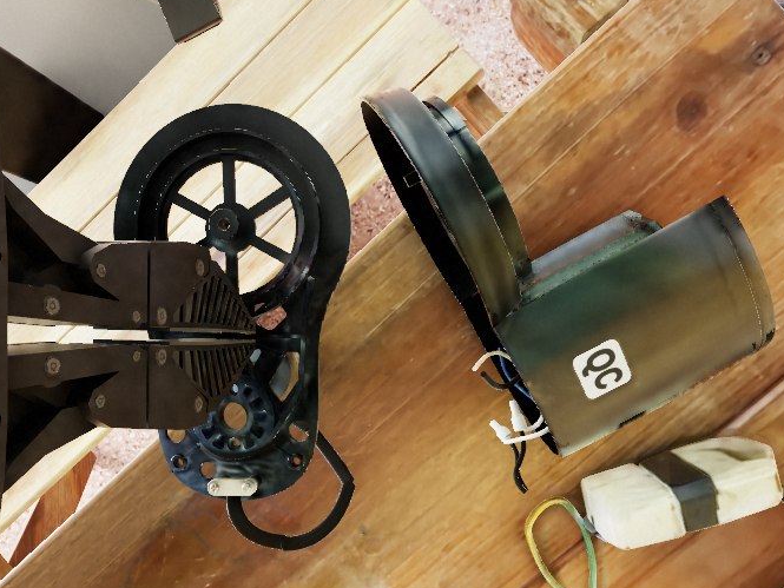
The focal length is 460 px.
From the tips of the fingers, how far is it to the cream taped box at (684, 481) in mm?
Answer: 241 millimetres.
Which side of the fingers is the black appliance housing at (548, 341) on, and how far over in mm?
Answer: 142 millimetres to the right.
vertical offset of the black appliance housing at (548, 341) from the tool axis in the end effector's frame in mm?
Answer: 2 millimetres down.
Depth estimate for the black appliance housing at (548, 341), please. I need it in mm.
Answer: 199 millimetres.
